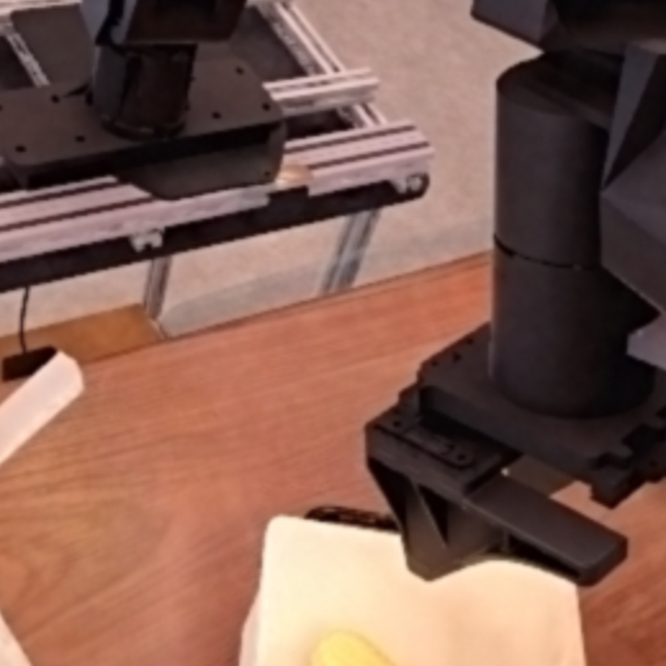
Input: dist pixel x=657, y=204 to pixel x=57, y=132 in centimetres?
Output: ~52.7 centimetres.
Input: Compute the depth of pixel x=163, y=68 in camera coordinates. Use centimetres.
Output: ~73.0 centimetres.
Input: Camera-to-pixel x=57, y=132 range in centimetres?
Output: ~74.9 centimetres.
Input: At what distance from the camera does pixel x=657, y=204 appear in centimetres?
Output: ~29.9 centimetres.
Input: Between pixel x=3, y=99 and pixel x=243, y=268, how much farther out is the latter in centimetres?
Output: ~95.9 centimetres.
